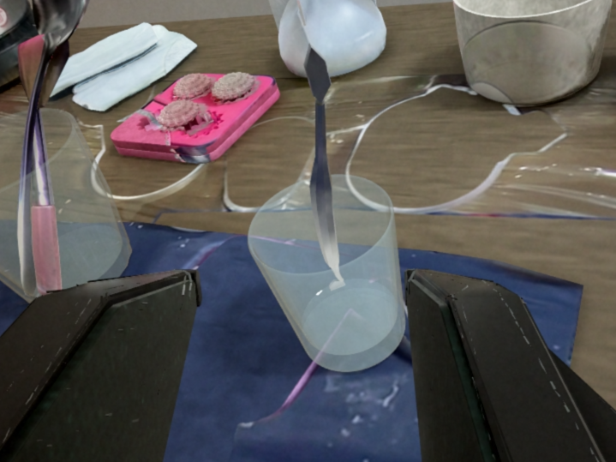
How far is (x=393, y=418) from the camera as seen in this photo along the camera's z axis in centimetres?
21.1

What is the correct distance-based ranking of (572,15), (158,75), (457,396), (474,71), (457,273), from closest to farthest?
1. (457,396)
2. (457,273)
3. (572,15)
4. (474,71)
5. (158,75)

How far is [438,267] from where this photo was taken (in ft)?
0.851

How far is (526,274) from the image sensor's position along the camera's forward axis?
24.4cm

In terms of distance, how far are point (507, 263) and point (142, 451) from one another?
0.210m

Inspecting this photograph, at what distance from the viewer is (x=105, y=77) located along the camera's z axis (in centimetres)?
49.9

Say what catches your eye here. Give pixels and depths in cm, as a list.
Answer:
- white crumpled tissue (140, 53): 52.3 cm
- white cup (530, 45): 30.7 cm

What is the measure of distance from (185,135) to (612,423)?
1.166ft

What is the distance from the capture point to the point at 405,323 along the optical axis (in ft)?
0.791

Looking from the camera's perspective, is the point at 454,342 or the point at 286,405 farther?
the point at 286,405

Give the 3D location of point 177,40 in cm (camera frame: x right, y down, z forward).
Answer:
(-11.0, -16.2, 52.3)

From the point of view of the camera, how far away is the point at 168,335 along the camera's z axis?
3.03 inches

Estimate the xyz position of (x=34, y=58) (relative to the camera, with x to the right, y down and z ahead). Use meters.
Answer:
(-0.123, -0.078, 0.282)

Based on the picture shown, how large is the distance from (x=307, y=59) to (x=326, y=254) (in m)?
0.110

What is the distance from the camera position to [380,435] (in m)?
0.208

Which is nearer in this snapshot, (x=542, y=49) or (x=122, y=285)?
(x=122, y=285)

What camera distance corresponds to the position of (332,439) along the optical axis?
21.2 cm

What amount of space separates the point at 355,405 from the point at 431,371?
6.39 inches
